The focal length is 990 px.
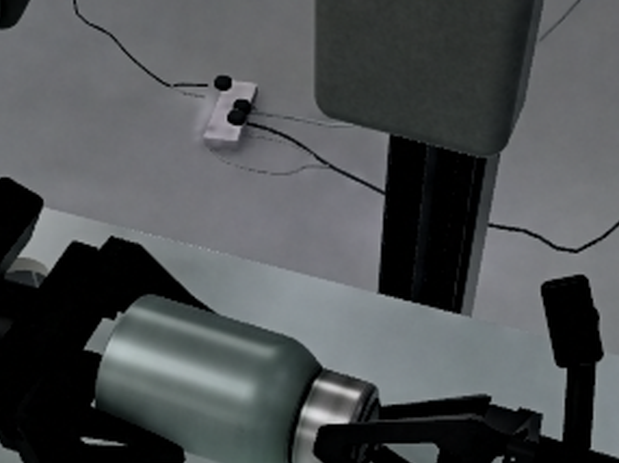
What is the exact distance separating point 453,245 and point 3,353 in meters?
0.611

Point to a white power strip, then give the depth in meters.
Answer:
(224, 120), 2.245 meters

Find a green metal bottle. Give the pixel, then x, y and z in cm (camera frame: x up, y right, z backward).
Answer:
(150, 386), at (-7.5, -7.6, -48.6)

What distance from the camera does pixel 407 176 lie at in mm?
1020

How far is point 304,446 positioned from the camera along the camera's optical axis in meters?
0.477

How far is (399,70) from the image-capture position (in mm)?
779

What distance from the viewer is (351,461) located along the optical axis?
464 millimetres

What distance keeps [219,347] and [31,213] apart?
4.20 inches

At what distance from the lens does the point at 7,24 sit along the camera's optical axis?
2.574 ft

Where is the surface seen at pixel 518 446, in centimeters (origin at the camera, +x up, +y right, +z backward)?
(-9.5, 9.2, -42.6)

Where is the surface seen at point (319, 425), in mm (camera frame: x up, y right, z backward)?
(-93, 5, -474)

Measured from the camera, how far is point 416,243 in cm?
107.7

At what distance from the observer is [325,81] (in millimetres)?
816

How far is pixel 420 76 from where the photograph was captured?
30.50 inches
